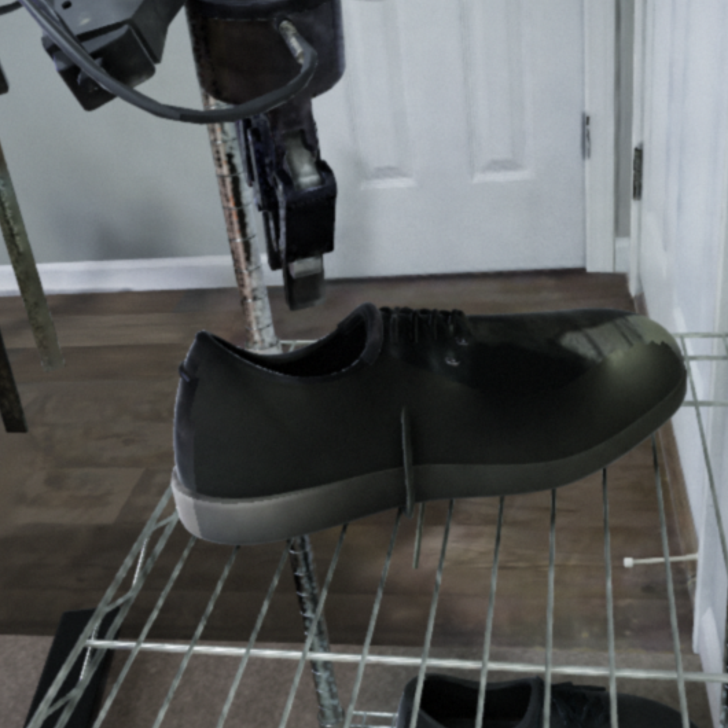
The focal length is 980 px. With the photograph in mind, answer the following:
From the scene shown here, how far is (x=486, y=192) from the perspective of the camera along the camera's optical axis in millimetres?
2168

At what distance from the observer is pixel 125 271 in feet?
7.847

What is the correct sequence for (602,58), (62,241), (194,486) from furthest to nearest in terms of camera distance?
(62,241), (602,58), (194,486)

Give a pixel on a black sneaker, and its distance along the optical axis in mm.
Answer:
[425,414], 561 mm

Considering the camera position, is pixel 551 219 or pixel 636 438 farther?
pixel 551 219

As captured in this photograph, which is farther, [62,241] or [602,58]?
[62,241]

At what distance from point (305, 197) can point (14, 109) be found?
78.66 inches

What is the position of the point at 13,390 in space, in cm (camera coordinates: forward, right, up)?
(74.8, -26.6, -2.0)

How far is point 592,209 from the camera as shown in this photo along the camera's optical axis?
2137 mm

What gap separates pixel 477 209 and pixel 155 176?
74.3cm

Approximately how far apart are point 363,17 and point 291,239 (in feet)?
5.473

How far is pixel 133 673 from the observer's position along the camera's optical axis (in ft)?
4.235

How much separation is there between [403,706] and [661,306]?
3.287 ft

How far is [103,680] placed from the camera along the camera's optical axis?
1223 millimetres

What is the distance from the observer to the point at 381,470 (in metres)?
0.570

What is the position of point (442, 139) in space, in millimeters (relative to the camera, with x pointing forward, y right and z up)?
(2123, 172, 488)

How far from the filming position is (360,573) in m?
1.420

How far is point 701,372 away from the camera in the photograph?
4.160 feet
